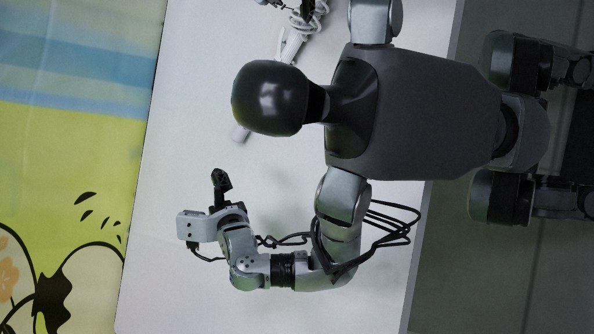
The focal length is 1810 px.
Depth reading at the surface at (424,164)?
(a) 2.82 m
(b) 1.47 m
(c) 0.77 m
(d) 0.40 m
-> (a) 2.82 m
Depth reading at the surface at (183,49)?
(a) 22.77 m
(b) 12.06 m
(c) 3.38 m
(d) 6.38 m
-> (c) 3.38 m
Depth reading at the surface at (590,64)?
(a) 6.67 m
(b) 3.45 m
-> (b) 3.45 m
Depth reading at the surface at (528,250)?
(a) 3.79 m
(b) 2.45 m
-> (a) 3.79 m
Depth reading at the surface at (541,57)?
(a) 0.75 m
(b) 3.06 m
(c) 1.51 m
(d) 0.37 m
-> (b) 3.06 m
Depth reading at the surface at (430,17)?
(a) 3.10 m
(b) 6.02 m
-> (a) 3.10 m
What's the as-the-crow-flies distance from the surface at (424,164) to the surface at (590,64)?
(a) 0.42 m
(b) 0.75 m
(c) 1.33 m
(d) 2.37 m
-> (b) 0.75 m
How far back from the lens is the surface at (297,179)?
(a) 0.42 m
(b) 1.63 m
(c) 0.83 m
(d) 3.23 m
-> (d) 3.23 m
